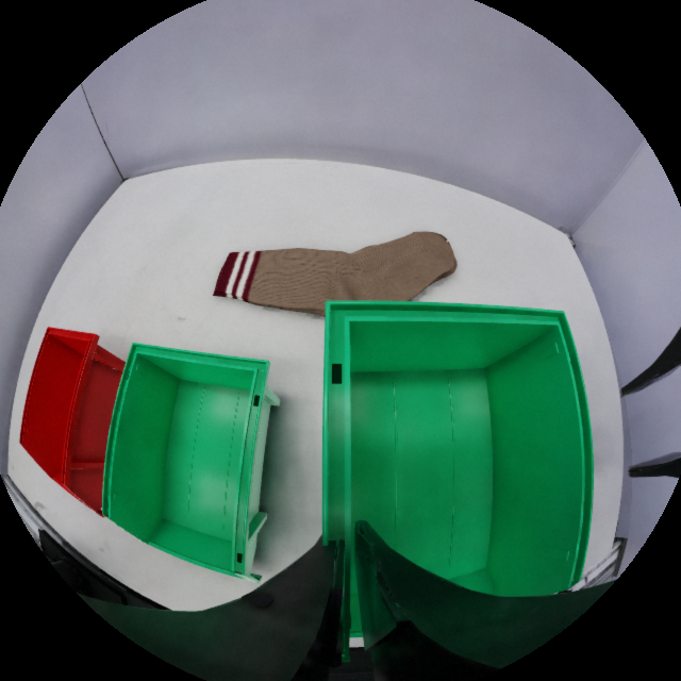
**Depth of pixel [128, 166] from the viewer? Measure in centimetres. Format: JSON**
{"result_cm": 35.9}

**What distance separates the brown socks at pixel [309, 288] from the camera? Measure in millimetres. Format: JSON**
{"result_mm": 255}

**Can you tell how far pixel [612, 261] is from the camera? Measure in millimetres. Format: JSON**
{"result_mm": 310}

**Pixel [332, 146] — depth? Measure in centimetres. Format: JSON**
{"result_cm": 38.4}

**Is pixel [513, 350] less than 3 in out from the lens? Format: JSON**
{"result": false}

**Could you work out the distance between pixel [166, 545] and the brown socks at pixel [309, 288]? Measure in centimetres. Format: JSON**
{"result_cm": 29.5}

